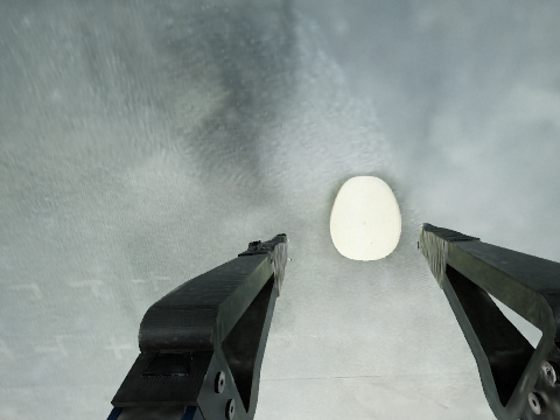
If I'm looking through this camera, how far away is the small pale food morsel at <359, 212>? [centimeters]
15.5cm
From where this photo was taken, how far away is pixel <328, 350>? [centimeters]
19.8cm
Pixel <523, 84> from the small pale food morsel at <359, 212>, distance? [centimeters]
9.7cm
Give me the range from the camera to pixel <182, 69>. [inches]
5.8in
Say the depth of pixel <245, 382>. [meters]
0.103m
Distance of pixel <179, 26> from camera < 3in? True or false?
False
